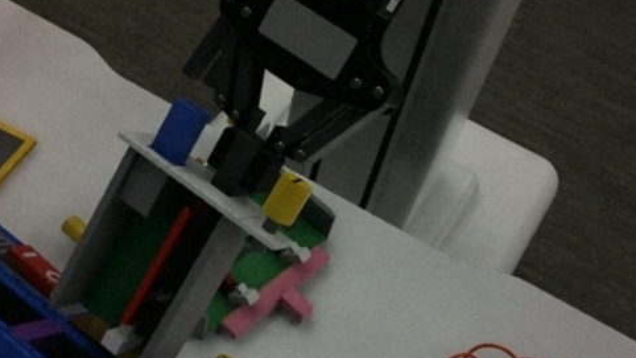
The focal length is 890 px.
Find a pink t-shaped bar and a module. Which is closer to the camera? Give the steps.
Pink t-shaped bar: pixel (297, 275), depth ≈ 64.3 cm
Module: pixel (169, 263), depth ≈ 41.7 cm
Depths: 41.7 < 64.3
Closer to the camera: module
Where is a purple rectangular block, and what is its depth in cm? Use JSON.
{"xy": [49, 337], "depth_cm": 46.0}
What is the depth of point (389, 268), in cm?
67.1
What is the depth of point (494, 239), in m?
1.258
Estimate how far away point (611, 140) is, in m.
1.866
